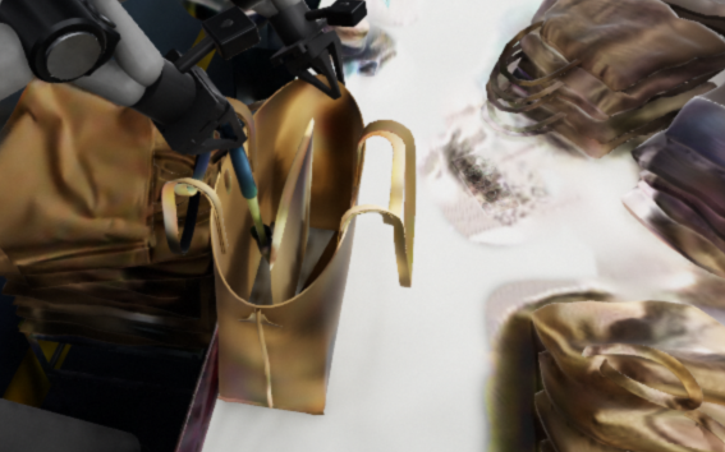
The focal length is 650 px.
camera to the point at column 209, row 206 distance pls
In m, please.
1.23
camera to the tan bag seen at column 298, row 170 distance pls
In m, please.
0.84
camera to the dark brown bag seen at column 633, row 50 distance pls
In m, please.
1.30
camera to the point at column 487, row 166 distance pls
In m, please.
1.28
